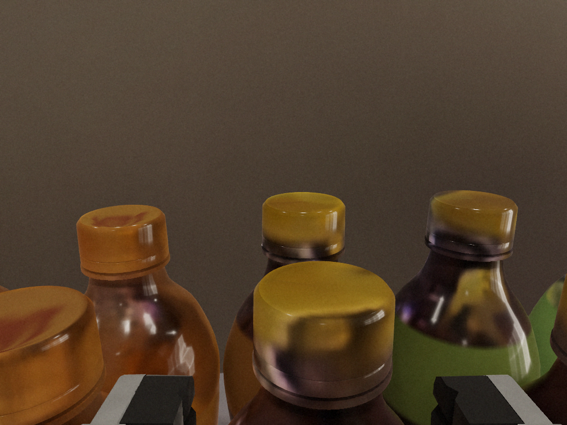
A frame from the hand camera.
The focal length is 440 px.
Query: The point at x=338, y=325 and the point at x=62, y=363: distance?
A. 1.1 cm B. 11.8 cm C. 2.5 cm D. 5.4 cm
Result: D
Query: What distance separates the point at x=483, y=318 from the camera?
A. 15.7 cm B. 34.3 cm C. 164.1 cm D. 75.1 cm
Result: A
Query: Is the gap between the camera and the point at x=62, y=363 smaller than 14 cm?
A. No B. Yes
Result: B
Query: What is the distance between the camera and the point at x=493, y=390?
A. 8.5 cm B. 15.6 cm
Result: A
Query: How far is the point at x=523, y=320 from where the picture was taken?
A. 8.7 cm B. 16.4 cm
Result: B
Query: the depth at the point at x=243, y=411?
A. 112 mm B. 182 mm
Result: A
